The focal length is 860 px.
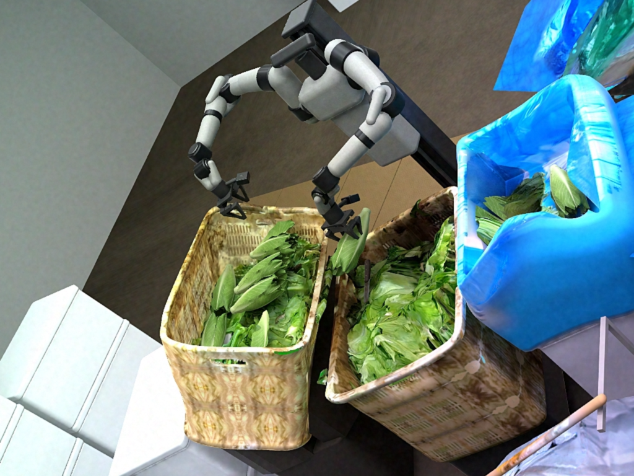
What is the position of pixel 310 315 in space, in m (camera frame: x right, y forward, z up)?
(-0.019, 2.550, -0.228)

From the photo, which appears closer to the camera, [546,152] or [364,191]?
[546,152]

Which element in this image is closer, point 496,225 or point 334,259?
point 496,225

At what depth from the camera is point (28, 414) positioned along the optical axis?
3453 mm

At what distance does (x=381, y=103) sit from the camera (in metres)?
2.40

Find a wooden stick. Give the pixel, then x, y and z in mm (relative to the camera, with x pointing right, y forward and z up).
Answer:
(572, 418), at (581, 1958, -409)

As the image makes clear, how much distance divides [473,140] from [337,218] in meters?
0.48

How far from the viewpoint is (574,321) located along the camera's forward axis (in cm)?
221.6

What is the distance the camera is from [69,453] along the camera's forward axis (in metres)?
3.52

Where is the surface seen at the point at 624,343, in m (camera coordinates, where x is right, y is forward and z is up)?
(0.748, 2.094, -0.255)

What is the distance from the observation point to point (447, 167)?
304.5 centimetres

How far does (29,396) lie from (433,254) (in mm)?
1927

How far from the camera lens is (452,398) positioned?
93.13 inches

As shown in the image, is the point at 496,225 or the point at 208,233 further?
the point at 208,233

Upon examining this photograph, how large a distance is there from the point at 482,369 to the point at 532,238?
0.44 meters

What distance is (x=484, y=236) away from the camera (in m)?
2.35

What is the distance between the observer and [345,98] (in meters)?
2.71

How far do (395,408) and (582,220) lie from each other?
30.39 inches
